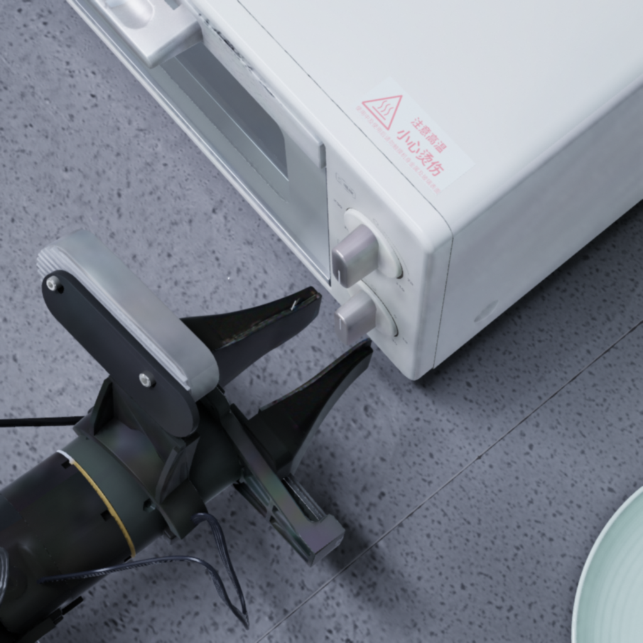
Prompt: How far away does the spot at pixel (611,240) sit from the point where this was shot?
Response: 81.2 cm.

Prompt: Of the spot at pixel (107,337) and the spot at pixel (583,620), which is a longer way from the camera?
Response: The spot at pixel (583,620).

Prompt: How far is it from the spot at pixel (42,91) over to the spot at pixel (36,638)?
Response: 33.8 cm.

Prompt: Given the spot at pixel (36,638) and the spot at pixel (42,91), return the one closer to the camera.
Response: The spot at pixel (36,638).

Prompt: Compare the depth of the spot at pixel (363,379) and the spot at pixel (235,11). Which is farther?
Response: The spot at pixel (363,379).

